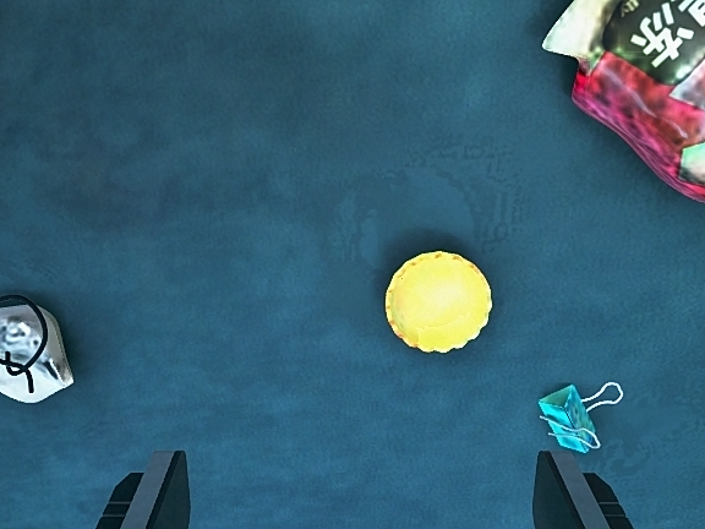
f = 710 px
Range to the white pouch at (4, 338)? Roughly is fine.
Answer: Roughly 12 inches.
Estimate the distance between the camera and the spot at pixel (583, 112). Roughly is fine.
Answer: 12 inches or so.
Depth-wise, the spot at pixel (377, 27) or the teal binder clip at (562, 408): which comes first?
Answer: The spot at pixel (377, 27) is the nearer one.
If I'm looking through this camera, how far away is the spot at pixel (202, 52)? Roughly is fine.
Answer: Around 11 inches.
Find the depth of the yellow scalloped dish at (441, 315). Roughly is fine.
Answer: Around 13 inches.
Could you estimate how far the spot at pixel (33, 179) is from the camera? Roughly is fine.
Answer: Somewhere near 12 inches.
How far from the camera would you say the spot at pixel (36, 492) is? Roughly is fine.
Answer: That's 14 inches.
